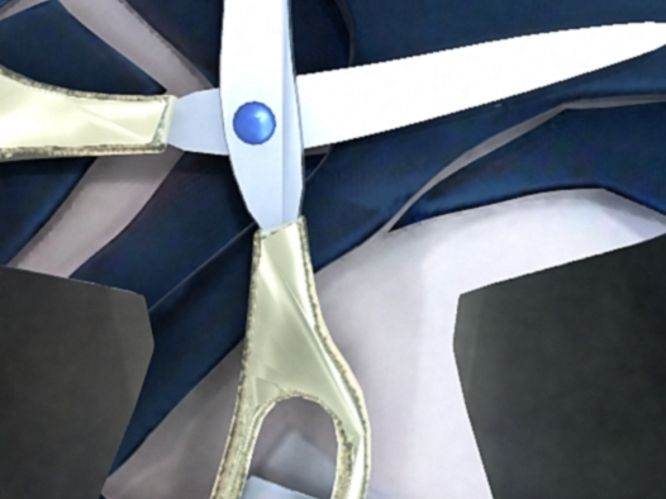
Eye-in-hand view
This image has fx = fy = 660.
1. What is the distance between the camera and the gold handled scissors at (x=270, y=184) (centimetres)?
14.8
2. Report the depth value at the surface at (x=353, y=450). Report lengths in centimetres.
15.2
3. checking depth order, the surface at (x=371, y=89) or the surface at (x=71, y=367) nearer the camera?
surface at (x=71, y=367)
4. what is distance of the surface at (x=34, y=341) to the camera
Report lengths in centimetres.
7.1
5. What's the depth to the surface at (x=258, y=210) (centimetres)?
14.8
